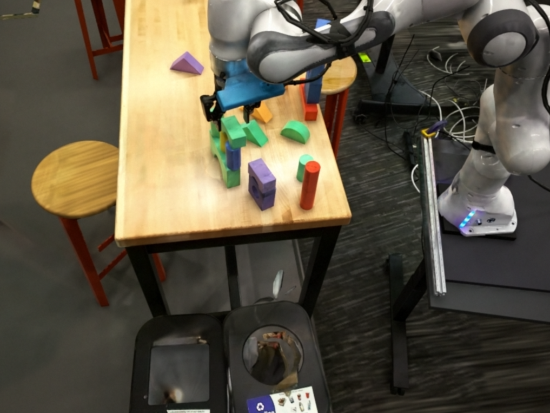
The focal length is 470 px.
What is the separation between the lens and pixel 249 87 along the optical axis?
3.058 ft

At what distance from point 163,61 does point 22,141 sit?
1.437 metres

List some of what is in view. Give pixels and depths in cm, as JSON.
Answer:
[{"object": "blue cylinder block", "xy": [231, 164], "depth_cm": 116.7}, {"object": "long red block", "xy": [312, 110], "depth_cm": 138.1}, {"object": "red cylinder block", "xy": [311, 175], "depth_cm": 110.6}]

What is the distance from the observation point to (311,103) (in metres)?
1.396

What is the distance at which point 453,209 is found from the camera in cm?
130.1

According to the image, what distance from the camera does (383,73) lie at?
281.3 cm

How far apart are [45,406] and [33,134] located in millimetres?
1470

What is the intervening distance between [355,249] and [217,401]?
1.134m

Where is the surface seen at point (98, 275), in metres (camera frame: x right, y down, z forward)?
(-0.697, 0.273, 1.849)

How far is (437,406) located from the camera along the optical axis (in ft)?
6.183

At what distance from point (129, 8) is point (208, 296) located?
1203mm

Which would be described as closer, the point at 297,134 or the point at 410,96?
the point at 297,134

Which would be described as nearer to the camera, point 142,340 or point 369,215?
point 142,340

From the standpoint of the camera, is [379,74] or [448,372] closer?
[448,372]

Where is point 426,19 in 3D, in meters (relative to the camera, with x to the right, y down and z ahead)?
(0.265, -0.326, 0.817)

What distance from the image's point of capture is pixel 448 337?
205.2 centimetres

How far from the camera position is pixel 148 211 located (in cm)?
119.1

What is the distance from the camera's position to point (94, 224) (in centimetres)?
227.2
